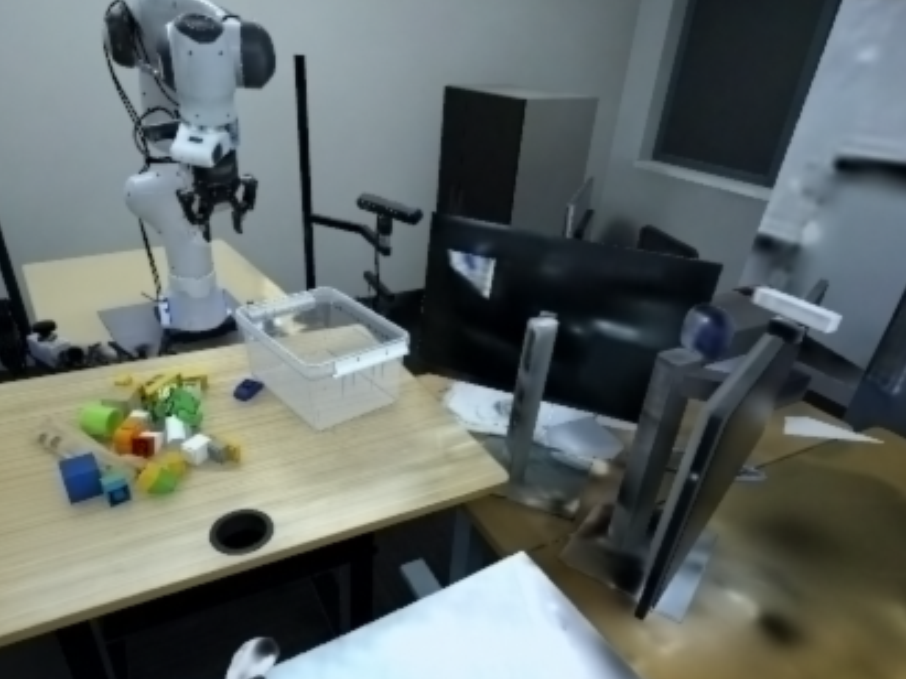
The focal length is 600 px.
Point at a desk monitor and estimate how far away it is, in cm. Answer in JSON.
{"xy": [481, 318], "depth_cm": 119.7}
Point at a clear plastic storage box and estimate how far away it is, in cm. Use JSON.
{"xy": [314, 347], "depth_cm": 139.0}
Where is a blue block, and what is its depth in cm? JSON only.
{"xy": [87, 481], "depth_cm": 93.6}
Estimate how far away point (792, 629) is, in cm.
98.6
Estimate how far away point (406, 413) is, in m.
1.20
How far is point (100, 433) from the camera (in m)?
1.08
